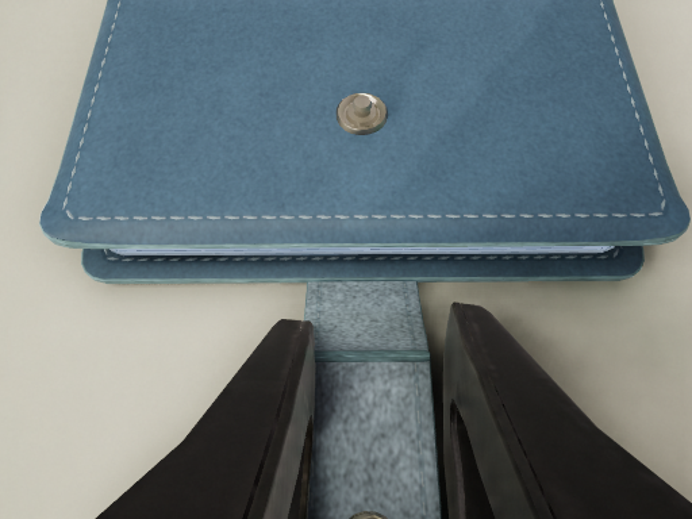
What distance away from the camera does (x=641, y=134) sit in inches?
3.59

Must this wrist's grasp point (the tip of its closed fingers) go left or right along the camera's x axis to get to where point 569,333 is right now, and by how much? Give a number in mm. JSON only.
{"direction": "right", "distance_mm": 37}

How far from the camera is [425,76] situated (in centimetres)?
9.8

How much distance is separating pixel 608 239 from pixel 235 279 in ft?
0.209

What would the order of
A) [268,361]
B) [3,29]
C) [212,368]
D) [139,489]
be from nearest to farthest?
[139,489] → [268,361] → [212,368] → [3,29]

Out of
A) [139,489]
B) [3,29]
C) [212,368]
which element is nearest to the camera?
[139,489]

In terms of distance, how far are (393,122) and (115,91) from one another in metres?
0.051

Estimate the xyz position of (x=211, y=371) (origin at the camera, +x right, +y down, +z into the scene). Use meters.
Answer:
(-0.023, 0.019, 0.092)

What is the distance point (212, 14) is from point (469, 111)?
5.5 cm

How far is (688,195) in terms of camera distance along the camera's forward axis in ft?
0.354

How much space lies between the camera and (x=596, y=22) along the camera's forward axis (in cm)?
10.4

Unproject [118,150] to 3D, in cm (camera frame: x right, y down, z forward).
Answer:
(-3.9, -1.9, 9.0)

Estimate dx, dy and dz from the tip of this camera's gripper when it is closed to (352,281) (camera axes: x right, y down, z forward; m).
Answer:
(-0.002, -0.011, 0.011)

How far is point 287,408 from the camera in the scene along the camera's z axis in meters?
0.056

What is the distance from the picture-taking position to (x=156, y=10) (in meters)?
0.106

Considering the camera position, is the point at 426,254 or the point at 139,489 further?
the point at 426,254

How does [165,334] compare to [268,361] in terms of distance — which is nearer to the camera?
[268,361]

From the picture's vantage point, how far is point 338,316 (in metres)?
0.090

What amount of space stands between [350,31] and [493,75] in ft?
0.095

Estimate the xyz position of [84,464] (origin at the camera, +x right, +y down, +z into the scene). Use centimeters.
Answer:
(-4.2, 3.3, 8.5)

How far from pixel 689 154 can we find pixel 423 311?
0.227ft

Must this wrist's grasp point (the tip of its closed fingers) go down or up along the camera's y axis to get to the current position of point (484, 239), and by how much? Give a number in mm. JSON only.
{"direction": "up", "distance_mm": 18}

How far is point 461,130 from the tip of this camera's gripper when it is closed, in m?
0.041

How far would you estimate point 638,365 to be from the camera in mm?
92

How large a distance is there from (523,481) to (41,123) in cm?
12.3

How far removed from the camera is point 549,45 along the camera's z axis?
0.331 feet
